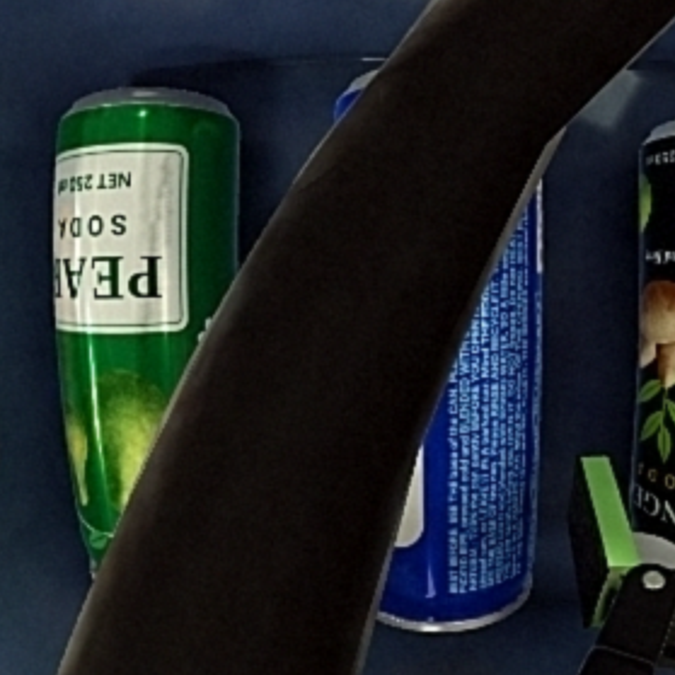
The camera depth at the spot at pixel (659, 143) is 13 centimetres.
The camera sees the spot at pixel (139, 218) at a depth of 14 centimetres.
Of the two, the spot at pixel (52, 470) and the spot at pixel (352, 601), the one nearest the camera is the spot at pixel (352, 601).
Seen from the camera, the spot at pixel (518, 269) lies at a depth of 13 centimetres.
Straight-line distance, the spot at pixel (603, 540) to the spot at pixel (671, 504): 3 centimetres.
